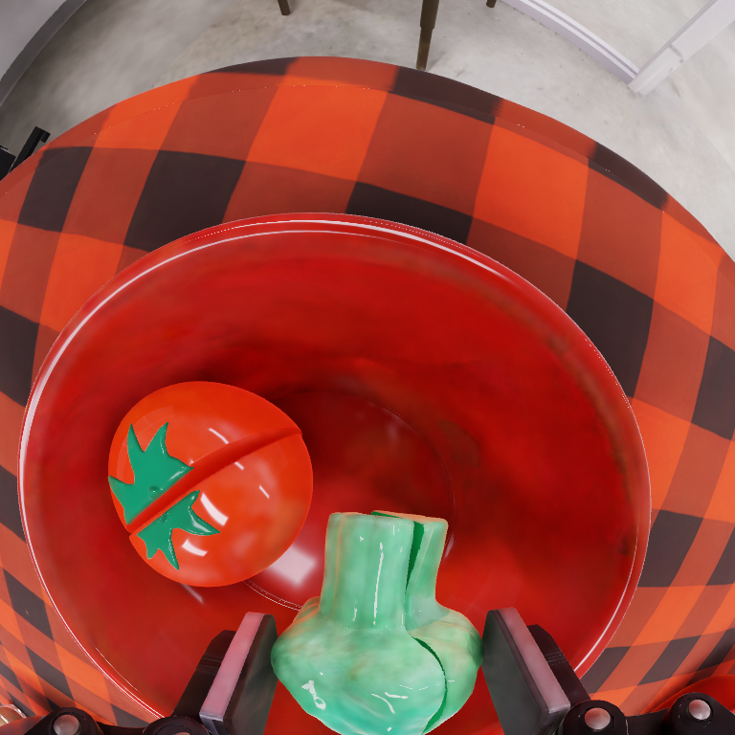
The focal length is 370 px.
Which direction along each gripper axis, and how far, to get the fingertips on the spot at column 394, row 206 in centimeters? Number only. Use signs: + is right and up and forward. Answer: [+0.5, +12.0, +3.8]
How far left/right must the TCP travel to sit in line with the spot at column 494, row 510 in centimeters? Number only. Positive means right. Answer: +3.7
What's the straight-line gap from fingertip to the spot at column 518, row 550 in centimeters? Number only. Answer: 4.9
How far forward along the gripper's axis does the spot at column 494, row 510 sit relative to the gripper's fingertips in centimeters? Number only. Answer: 2.8
